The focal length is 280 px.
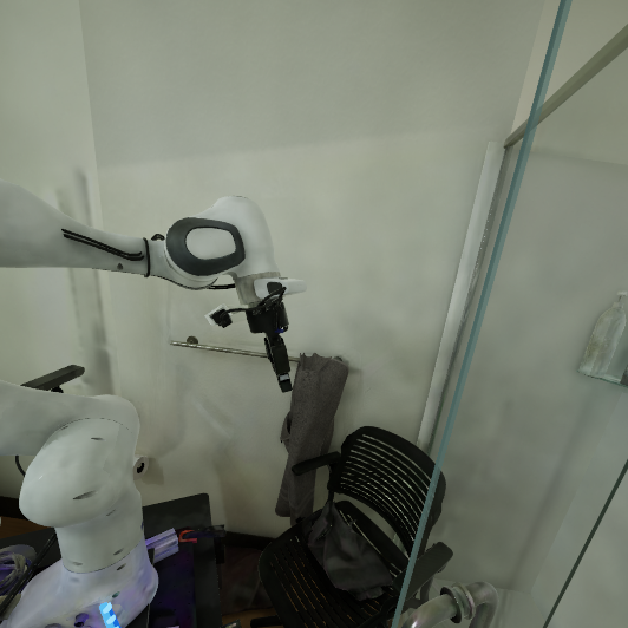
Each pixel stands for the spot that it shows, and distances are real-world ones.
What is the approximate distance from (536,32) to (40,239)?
1352 millimetres

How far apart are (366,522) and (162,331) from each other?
1.166 meters

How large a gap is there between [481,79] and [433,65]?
15.4 cm

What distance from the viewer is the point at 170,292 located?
4.028 feet

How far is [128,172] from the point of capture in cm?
120.4

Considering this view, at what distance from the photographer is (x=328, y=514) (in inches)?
39.53

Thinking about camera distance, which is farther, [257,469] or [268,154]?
[257,469]

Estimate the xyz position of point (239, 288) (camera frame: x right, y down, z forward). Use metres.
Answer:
(-0.126, -0.028, 0.542)

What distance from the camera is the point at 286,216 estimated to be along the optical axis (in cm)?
112.0

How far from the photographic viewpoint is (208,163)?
3.773 ft

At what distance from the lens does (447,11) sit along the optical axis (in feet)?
3.214

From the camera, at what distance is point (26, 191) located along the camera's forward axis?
43.3cm

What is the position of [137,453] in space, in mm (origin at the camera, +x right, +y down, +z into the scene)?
(-827, 707, 1349)

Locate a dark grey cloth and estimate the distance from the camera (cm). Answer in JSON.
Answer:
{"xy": [341, 543], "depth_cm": 89.4}

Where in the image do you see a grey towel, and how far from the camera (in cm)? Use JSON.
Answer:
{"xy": [309, 436], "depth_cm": 104.4}

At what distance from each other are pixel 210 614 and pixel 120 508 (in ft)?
1.127

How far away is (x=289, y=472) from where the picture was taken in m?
1.028

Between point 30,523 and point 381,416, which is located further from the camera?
point 30,523

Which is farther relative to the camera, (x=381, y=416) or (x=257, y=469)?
(x=257, y=469)
